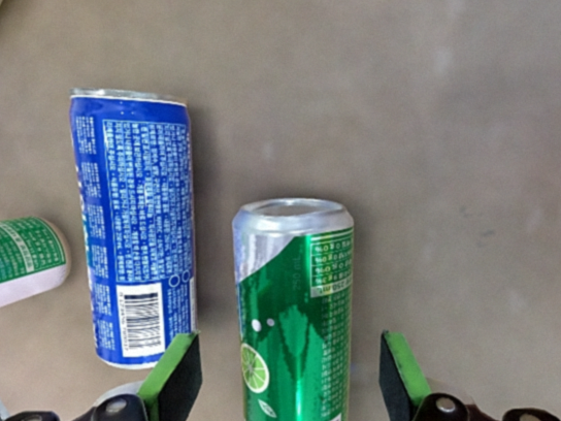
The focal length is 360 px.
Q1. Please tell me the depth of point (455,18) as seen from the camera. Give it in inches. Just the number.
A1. 5.7

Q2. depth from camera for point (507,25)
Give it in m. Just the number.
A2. 0.137

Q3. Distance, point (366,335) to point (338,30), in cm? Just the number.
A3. 14.6

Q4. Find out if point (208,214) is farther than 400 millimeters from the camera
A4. no

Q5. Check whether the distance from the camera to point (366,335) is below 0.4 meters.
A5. yes

